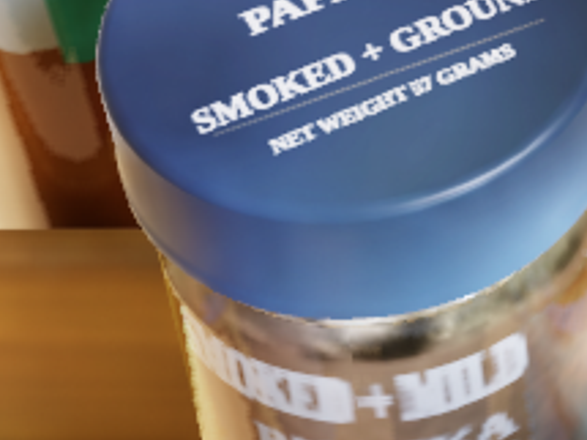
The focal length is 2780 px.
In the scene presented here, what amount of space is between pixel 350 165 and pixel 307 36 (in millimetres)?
17

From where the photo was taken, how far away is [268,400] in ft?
0.914

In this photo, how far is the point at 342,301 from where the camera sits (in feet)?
0.853

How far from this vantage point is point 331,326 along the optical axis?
26.8cm

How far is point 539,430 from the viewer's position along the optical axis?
28.5 centimetres

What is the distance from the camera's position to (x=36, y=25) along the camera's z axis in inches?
12.73

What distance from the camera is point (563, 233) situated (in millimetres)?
265

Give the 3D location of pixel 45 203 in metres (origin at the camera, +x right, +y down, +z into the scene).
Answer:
(-0.031, -0.002, 0.349)

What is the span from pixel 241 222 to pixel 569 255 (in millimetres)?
37

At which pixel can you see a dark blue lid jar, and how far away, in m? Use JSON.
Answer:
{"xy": [331, 97], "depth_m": 0.260}

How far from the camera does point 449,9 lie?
26.5 centimetres

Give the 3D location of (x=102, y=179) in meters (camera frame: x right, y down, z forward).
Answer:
(-0.023, -0.005, 0.343)

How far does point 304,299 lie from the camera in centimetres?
26.1
